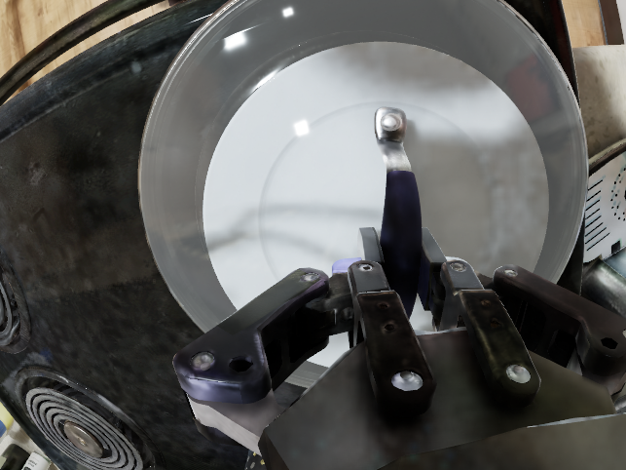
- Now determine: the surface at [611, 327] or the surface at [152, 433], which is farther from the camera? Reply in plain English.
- The surface at [152, 433], I'd say.
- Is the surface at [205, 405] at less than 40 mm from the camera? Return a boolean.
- False
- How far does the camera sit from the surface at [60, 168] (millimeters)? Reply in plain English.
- The camera is 243 mm from the surface at [60, 168].
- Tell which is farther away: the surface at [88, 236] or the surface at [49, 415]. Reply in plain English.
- Probably the surface at [49, 415].
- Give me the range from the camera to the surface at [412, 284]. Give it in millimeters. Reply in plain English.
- It's 145 mm away.
